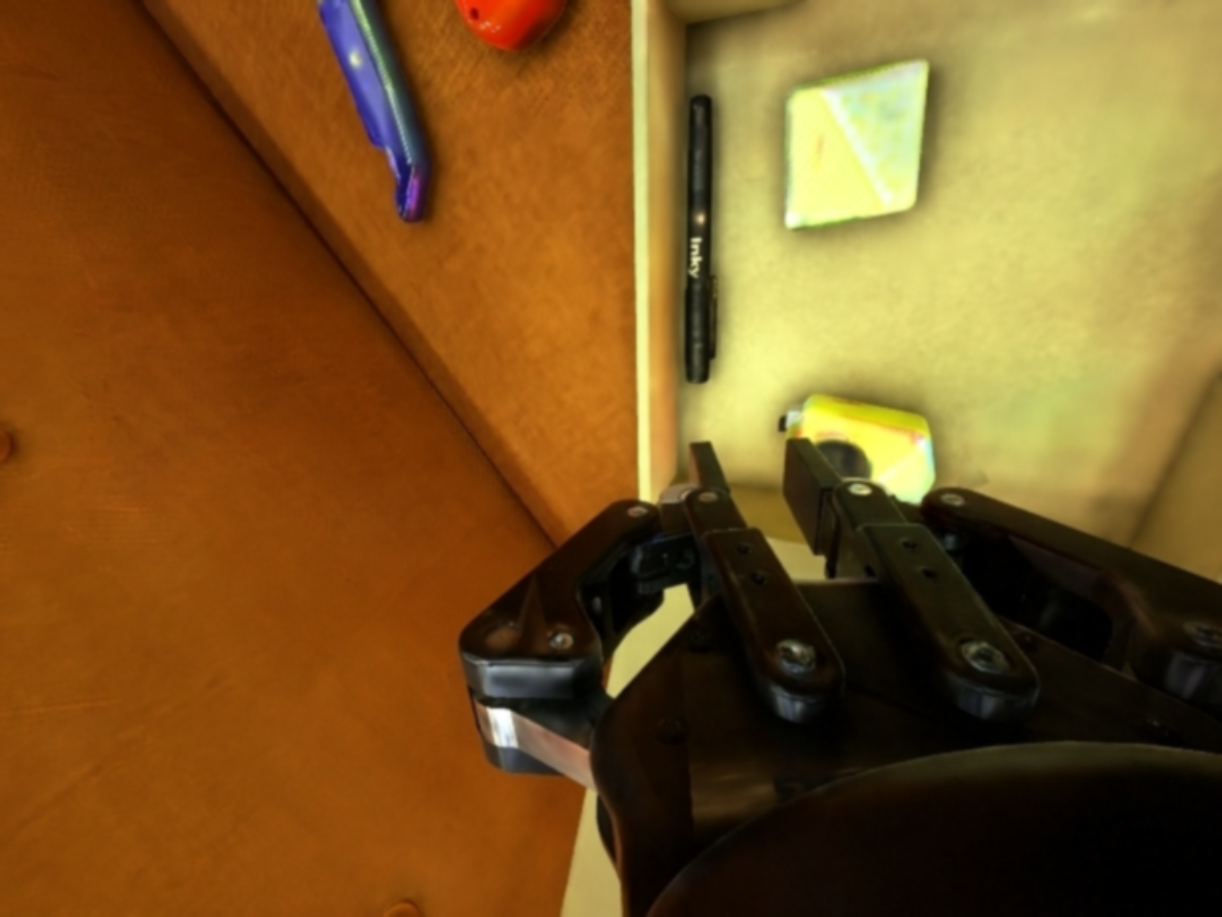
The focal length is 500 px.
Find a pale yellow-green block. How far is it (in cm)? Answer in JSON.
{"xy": [826, 145], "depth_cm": 20.7}
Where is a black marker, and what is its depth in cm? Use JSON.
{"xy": [702, 187], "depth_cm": 24.2}
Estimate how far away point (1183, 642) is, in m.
0.073
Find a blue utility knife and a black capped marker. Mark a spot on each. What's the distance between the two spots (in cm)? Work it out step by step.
Blue utility knife: at (376, 51), depth: about 28.0 cm
Black capped marker: at (704, 316), depth: about 26.6 cm
Difference across the image: about 23.7 cm
Depth difference = 28.0 - 26.6 = 1.4 cm
Straight-line distance = sqrt(difference across the image^2 + depth difference^2) = sqrt(23.7^2 + 1.4^2) = 23.7 cm
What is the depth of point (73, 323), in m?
0.274
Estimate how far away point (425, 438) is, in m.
0.383
